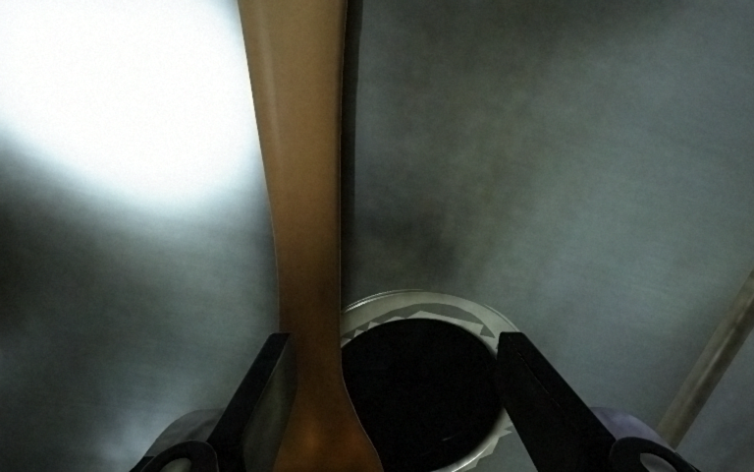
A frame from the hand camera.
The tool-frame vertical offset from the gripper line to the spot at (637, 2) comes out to 11.0 centimeters up.
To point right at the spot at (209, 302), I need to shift 7.0 centimeters to the left and 0.9 centimeters up.
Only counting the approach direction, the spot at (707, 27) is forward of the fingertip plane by 2.1 centimeters.
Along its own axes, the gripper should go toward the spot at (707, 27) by 10.1 centimeters to the right and 10.4 centimeters up.
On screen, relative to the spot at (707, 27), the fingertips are lower.
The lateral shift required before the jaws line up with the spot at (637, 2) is 7.6 centimeters to the right.
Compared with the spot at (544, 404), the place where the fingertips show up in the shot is higher.
